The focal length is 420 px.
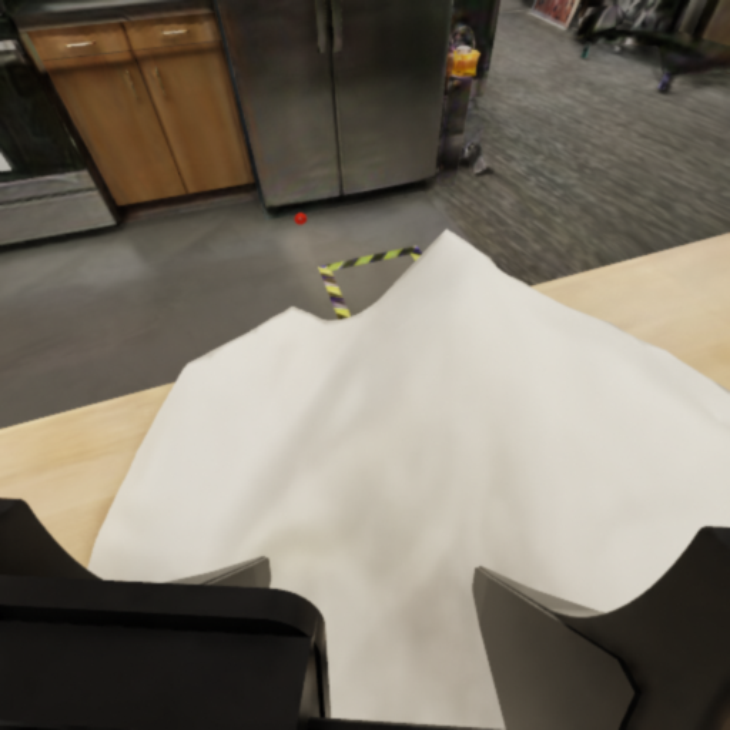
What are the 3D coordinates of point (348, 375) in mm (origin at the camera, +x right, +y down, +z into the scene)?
(-9, 6, 231)

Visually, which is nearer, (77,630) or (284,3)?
(77,630)

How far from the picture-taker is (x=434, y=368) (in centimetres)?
20.1

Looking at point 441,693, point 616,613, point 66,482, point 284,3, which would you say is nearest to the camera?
point 616,613

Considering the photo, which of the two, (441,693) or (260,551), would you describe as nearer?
(441,693)

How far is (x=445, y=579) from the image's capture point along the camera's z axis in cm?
16.7

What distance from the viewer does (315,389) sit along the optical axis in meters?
0.238

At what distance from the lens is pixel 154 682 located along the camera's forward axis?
33 millimetres

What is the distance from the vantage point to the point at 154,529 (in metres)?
0.201

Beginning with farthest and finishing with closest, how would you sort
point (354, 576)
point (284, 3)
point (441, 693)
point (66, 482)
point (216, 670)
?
point (284, 3) > point (66, 482) > point (354, 576) > point (441, 693) > point (216, 670)

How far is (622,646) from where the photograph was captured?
0.063 m

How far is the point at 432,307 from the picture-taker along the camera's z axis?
8.45 inches

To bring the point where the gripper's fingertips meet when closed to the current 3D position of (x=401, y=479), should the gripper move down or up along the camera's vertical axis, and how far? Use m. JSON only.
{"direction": "up", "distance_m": 0.023}

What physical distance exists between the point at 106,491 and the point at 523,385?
22.3cm

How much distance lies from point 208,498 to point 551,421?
167 millimetres

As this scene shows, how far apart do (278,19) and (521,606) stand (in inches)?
79.23

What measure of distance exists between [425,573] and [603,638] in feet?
0.365

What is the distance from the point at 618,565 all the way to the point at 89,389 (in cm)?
175.7

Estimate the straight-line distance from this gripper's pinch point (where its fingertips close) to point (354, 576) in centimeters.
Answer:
3.1

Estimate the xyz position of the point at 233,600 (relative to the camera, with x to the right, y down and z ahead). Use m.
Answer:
(-0.012, 0.022, 0.038)

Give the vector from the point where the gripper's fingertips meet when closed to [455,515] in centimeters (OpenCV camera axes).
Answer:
(3.6, -1.1, 2.4)

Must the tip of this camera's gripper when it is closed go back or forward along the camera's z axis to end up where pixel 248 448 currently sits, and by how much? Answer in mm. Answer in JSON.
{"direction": "forward", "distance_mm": 73}

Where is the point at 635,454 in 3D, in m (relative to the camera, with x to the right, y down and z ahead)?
(0.113, 0.037, 0.174)

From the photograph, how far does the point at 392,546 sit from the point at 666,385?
0.148 metres

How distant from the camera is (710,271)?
1.040 ft

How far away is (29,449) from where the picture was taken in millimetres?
242
